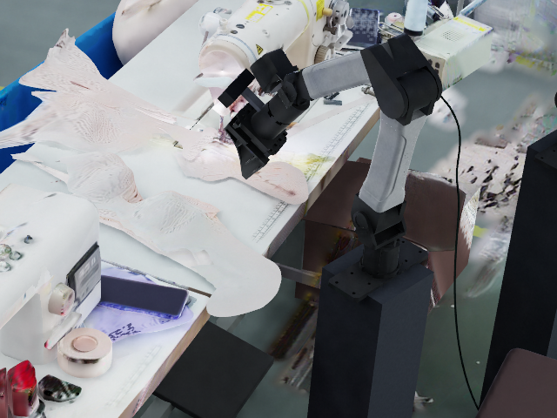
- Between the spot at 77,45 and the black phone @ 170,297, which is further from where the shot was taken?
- The spot at 77,45.
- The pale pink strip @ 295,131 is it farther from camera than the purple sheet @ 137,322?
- Yes.
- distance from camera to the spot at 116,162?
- 2.80 metres.
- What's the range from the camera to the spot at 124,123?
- 3.00 metres.
